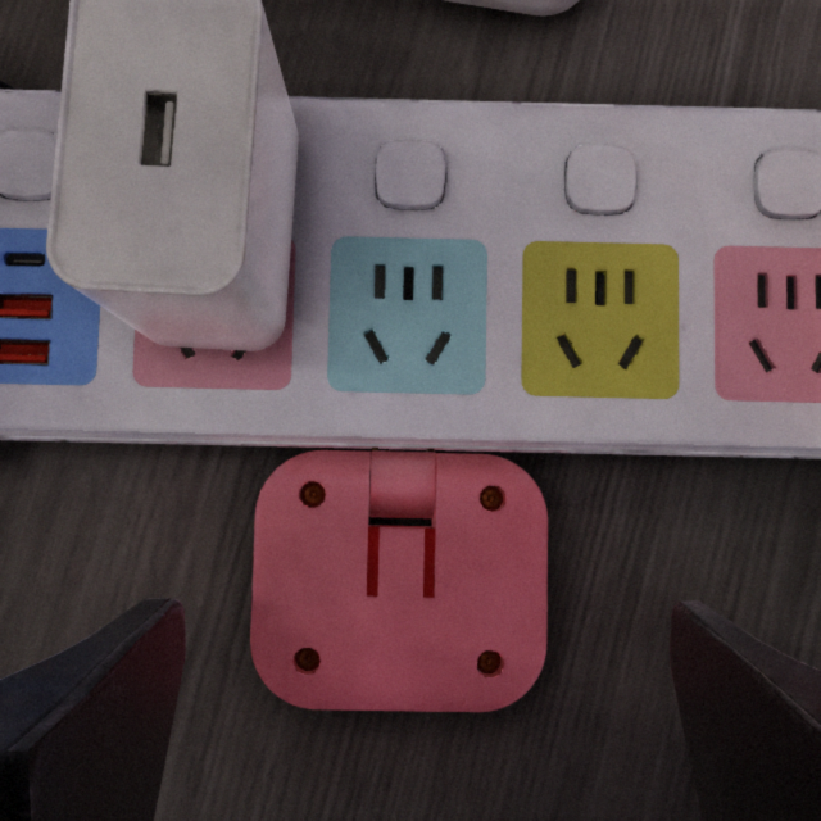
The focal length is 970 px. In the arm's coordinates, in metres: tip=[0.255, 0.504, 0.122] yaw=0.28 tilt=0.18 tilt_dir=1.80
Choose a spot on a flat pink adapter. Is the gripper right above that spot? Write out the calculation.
Flat pink adapter: at (326, 642)
Where the gripper would land: (419, 651)
Error right in the image: about -0.020 m
Error up in the image: about 0.003 m
Image right, in the arm's axes = (cos(yaw), sin(yaw)) = (cos(0.28), sin(0.28)) = (0.961, 0.276)
Image up, in the arm's axes = (-sin(yaw), cos(yaw)) = (-0.276, 0.961)
Move = error right * image right + error up * image up = -0.020 * (0.961, 0.276) + 0.003 * (-0.276, 0.961) = (-0.020, -0.003) m
Goal = tip + move = (0.255, 0.504) + (-0.020, -0.003) = (0.235, 0.501) m
Length of the move = sqrt((-0.020)^2 + (-0.003)^2) = 0.02022 m
Lined up (within 0.02 m)? 0.02022 >= 0.02, so no
